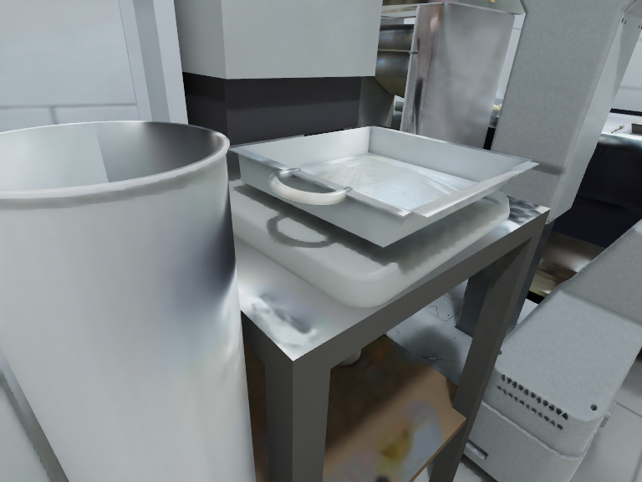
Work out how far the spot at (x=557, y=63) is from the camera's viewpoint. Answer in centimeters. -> 67.7 cm
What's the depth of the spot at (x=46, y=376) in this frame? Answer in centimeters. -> 20.2 cm
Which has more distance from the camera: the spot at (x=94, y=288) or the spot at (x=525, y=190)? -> the spot at (x=525, y=190)
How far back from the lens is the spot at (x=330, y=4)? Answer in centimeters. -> 48.6 cm
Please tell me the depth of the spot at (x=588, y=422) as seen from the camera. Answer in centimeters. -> 68.1 cm
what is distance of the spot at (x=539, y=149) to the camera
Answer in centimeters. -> 73.9 cm
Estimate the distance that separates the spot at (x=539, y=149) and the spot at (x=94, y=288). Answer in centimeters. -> 81.2 cm
